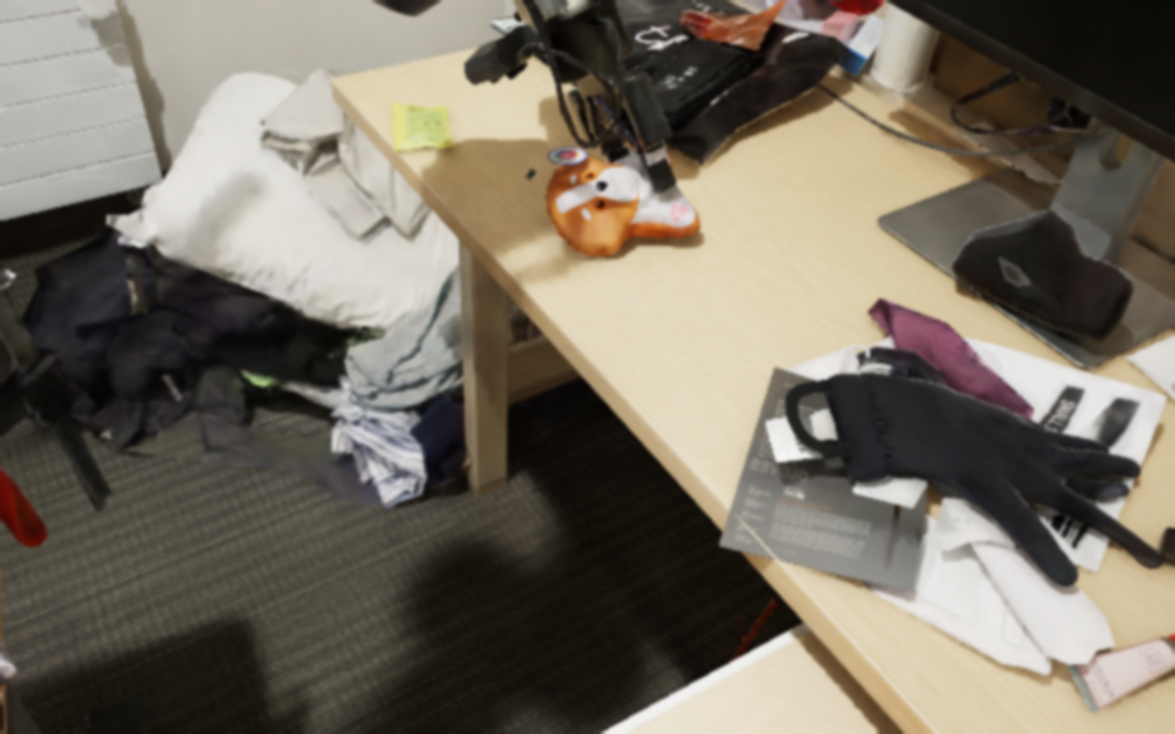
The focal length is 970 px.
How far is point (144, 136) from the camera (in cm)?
197.9
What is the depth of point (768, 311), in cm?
84.4
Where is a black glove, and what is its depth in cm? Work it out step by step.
Pixel: (865, 417)
Opposite edges: (791, 387), (1150, 545)
Size in pixels = √((1150 − 791)² + (545 − 387)²) = 392 px
Physical size ≈ 26.5 cm
Depth = focal length × physical size / size in pixels = 970 × 26.5 / 392 = 65.6 cm
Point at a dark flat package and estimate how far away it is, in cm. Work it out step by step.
Pixel: (845, 536)
Opposite edges: (747, 456), (925, 511)
Size in pixels = √((925 − 747)² + (511 − 456)²) = 186 px
Physical size ≈ 12.5 cm
Depth = focal length × physical size / size in pixels = 970 × 12.5 / 186 = 65.2 cm
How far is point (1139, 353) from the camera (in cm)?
82.7
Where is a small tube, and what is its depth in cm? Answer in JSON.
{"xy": [1106, 674], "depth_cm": 58.4}
